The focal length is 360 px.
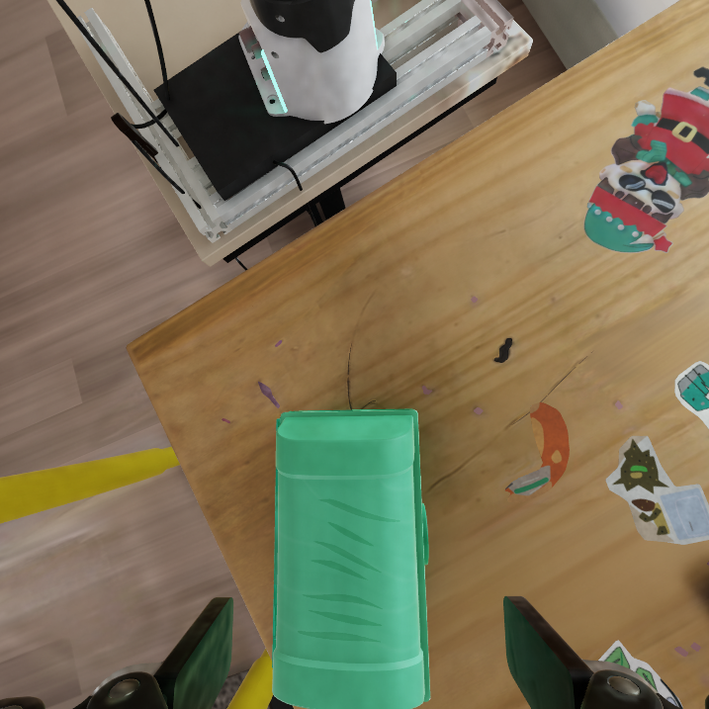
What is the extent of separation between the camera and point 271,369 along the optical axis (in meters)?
0.279

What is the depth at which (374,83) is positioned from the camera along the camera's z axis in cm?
49.1

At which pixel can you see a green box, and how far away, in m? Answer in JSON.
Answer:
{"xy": [321, 529], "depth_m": 0.161}

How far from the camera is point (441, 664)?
0.756 ft

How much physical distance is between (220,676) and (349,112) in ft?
1.866

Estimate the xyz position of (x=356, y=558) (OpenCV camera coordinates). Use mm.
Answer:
(1, 90, 157)

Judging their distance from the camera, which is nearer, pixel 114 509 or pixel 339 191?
pixel 339 191

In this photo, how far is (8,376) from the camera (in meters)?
1.382

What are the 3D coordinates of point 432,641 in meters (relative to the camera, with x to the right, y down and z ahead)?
(0.052, 0.190, 0.233)

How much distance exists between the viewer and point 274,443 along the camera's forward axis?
269 millimetres

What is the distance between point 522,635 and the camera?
0.099 metres

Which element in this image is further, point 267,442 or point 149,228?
point 149,228

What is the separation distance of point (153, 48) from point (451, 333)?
29.18 inches

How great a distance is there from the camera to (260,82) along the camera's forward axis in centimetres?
51.0

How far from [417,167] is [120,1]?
752mm

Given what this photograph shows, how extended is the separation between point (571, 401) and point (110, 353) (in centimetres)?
152.4

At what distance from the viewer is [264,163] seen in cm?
49.7

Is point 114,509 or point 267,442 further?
point 114,509
